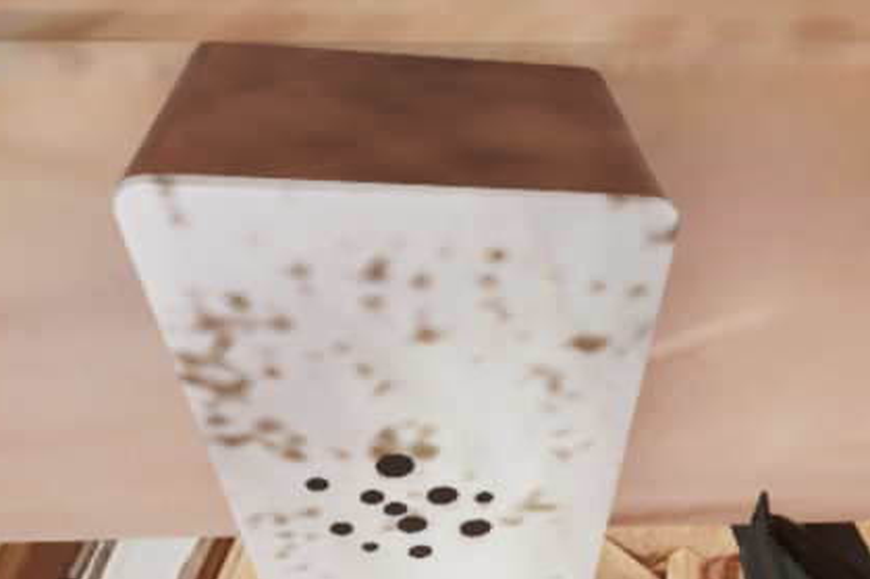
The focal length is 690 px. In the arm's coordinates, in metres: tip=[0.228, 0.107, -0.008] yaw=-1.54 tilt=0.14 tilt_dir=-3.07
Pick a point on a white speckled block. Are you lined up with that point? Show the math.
White speckled block: at (395, 432)
Where the gripper would land: (429, 498)
Gap right in the image ≈ -0.004 m
Gap up in the image ≈ 0.017 m
Image right, in the arm's axes = (cos(yaw), sin(yaw)) = (cos(-1.54), sin(-1.54)) = (0.031, -1.000)
Image up, in the arm's axes = (-sin(yaw), cos(yaw)) = (1.000, 0.031)
Move = gap right × image right + gap up × image up = -0.004 × (0.031, -1.000) + 0.017 × (1.000, 0.031) = (0.017, 0.005) m
Target = tip + move = (0.228, 0.107) + (0.017, 0.005) = (0.245, 0.112) m
Distance to move = √(0.017² + 0.005²) = 0.018 m
Lined up (within 0.02 m)? 0.018 < 0.02, so yes
